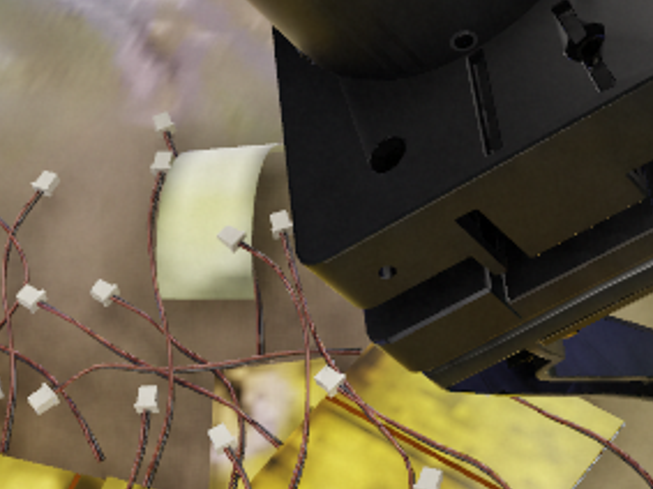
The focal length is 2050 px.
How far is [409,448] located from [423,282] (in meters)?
0.076

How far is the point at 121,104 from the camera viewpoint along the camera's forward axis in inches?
17.01

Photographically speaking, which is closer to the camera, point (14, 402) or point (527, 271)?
point (527, 271)

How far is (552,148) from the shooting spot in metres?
0.261

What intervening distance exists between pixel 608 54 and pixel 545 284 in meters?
0.035

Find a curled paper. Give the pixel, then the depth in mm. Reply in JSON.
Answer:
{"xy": [197, 204], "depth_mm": 390}

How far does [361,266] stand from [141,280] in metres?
0.131

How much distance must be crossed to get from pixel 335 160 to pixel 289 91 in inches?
0.75

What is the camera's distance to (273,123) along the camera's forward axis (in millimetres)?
419

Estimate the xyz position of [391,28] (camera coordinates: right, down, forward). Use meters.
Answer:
(0.009, -0.029, 0.274)

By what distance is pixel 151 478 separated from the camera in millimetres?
357

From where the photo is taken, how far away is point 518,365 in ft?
1.002

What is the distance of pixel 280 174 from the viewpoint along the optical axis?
410mm

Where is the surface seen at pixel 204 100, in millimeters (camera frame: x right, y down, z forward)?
(-26, -30, 428)

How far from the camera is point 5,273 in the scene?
404mm

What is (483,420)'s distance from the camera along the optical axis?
357 millimetres
